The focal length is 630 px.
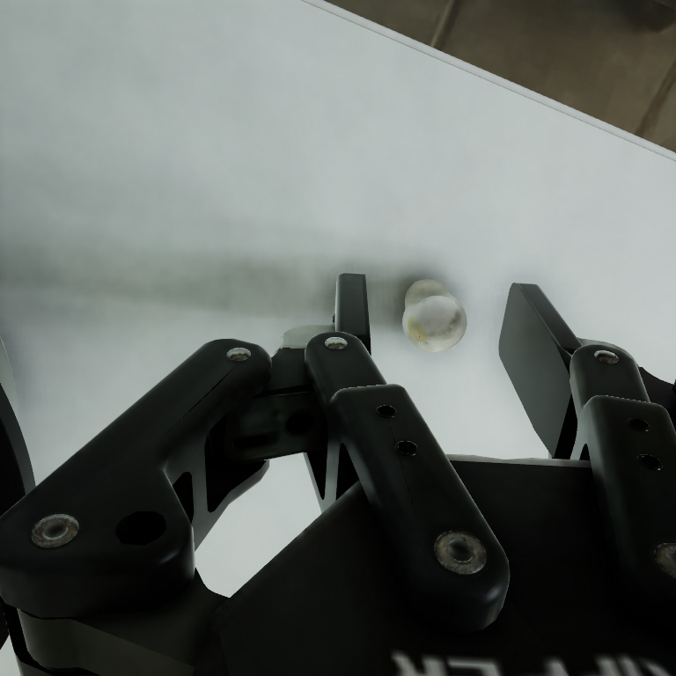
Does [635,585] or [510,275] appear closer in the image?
[635,585]

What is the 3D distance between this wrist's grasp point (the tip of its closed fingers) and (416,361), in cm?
2.1

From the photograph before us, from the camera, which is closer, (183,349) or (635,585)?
(635,585)

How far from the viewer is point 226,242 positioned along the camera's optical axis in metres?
0.169

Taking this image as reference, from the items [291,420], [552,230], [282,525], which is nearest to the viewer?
[291,420]

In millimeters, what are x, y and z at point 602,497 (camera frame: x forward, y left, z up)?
(86, -36, -22)

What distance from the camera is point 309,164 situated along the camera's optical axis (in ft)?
0.528

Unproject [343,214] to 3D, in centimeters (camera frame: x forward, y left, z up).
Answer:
(16.6, -0.2, 3.3)

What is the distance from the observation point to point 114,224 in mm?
166

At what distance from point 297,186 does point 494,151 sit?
0.168 ft

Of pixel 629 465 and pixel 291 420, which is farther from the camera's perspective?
pixel 291 420

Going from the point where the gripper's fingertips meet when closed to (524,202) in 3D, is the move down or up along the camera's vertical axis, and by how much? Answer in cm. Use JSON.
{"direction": "up", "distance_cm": 2.9}

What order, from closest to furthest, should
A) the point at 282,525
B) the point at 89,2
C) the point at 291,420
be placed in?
the point at 291,420, the point at 89,2, the point at 282,525

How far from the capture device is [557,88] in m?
0.859

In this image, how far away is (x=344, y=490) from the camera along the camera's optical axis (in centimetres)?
10.3

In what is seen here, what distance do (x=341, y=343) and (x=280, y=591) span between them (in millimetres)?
56

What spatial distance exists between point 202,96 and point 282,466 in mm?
111

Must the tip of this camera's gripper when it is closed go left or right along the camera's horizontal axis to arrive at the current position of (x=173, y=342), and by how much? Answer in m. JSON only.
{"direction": "left", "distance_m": 0.072}

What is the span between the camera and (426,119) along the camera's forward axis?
0.157 metres

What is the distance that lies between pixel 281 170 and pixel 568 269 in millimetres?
83

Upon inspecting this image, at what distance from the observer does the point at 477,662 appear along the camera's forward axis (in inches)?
2.60

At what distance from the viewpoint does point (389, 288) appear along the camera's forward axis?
0.175m

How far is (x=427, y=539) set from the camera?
7.2 cm

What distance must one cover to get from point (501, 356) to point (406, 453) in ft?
0.303

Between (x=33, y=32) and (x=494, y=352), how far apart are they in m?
0.144

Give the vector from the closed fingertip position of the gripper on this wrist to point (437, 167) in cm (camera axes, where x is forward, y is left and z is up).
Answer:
(-0.7, -0.1, 3.7)

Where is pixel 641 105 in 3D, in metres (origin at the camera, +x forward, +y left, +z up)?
(0.870, -0.420, 0.322)
